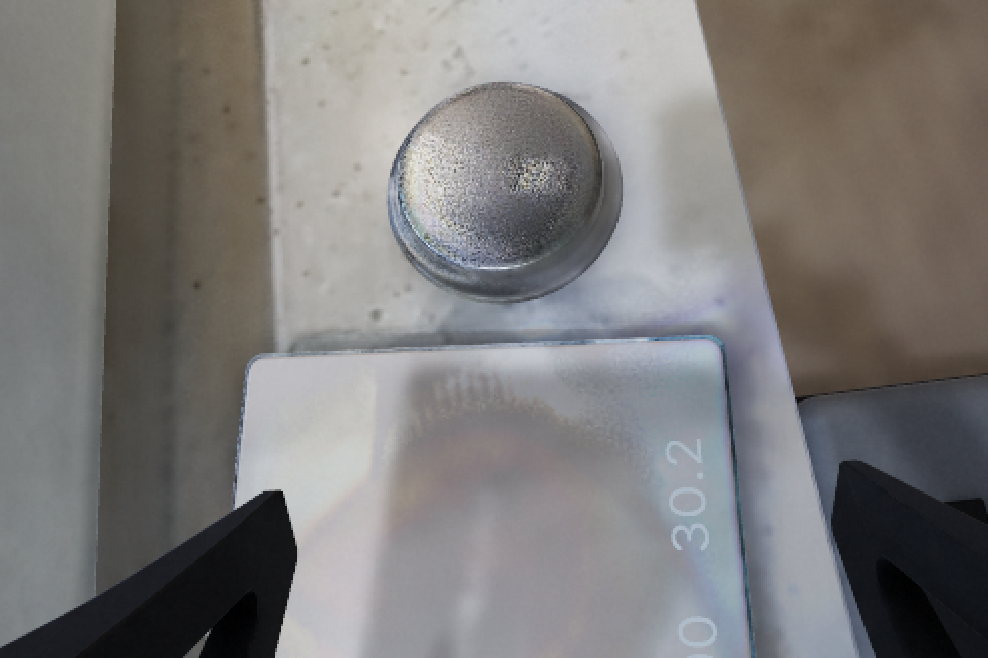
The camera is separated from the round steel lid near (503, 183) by 19.0 centimetres.
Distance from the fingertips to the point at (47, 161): 13.2 centimetres.
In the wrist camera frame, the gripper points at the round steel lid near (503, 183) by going up.
